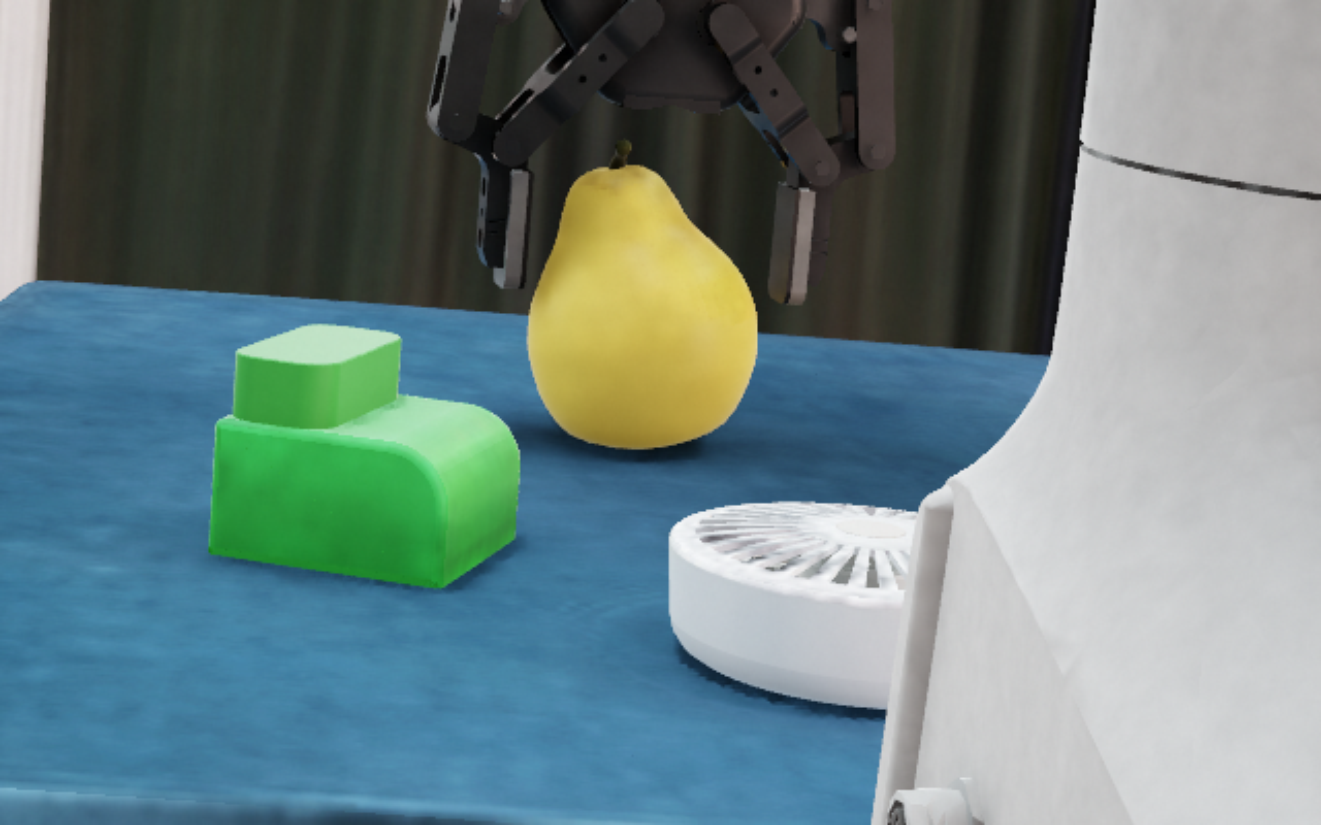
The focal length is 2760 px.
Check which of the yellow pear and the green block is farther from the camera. yellow pear
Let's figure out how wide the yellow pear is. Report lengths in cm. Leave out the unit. 7.2
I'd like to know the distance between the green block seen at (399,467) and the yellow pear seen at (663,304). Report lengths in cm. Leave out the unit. 18.6
